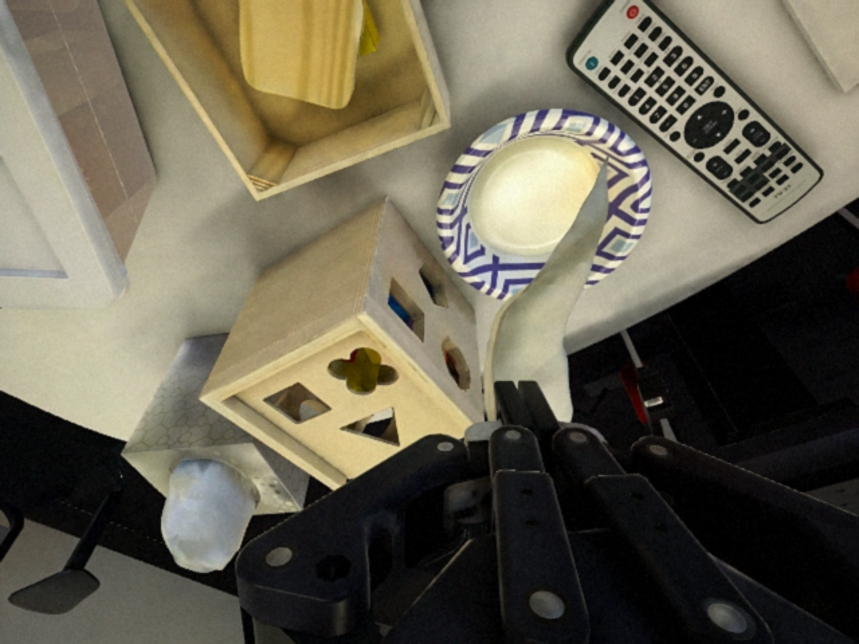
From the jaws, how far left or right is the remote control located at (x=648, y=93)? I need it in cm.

10.6 centimeters right

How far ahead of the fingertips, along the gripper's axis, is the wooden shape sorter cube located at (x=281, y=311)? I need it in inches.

6.3 inches

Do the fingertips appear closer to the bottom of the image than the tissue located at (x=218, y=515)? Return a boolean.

False

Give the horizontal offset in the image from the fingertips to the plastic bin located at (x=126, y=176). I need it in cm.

22.5 centimeters left

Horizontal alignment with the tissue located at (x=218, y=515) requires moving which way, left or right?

Left

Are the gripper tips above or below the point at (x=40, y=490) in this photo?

Above

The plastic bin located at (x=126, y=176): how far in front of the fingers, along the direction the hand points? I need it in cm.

16.5 centimeters

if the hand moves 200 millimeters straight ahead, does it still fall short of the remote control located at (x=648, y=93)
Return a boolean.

False

